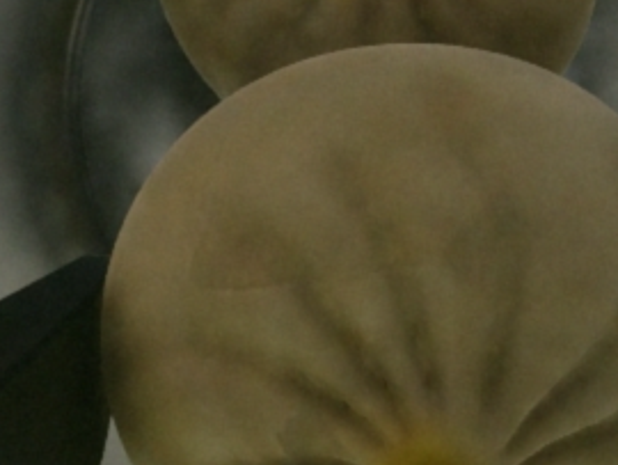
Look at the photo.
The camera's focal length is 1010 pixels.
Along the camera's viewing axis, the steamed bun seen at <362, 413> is 8 centimetres out.
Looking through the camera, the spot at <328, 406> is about 8 centimetres away.
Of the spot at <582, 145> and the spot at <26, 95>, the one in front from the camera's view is the spot at <582, 145>.
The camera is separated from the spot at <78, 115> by 15 centimetres.
